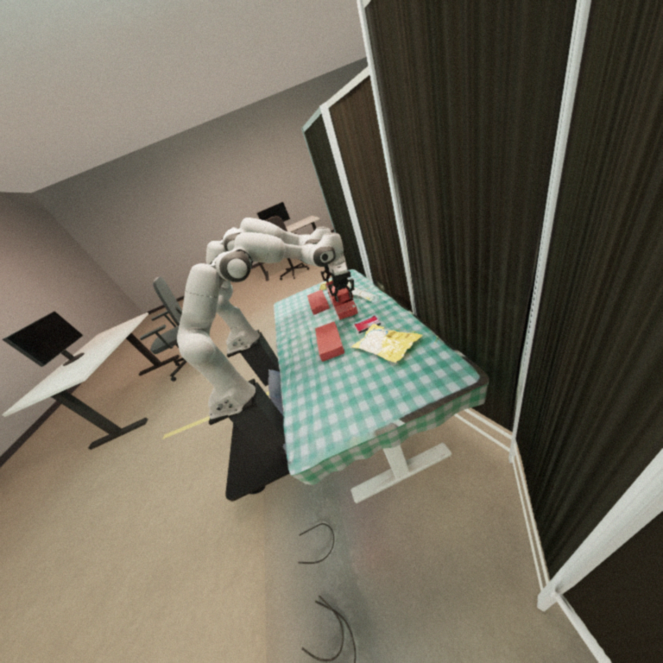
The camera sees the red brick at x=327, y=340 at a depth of 1143 millimetres.
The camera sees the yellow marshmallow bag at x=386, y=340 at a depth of 1005 millimetres.
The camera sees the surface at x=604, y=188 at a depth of 356 millimetres.
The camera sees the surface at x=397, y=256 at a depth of 1741 millimetres.
